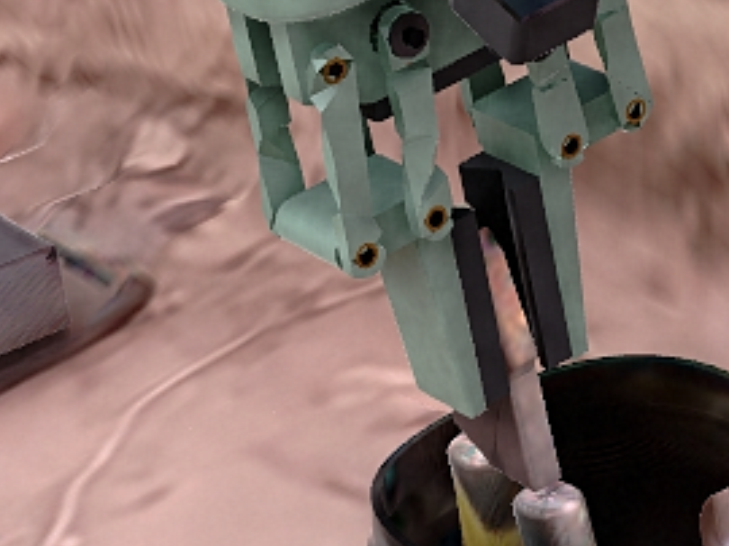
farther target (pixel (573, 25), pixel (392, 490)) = pixel (392, 490)
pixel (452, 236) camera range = 757 mm
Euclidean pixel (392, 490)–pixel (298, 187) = 117 mm
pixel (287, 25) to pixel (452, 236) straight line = 74 mm
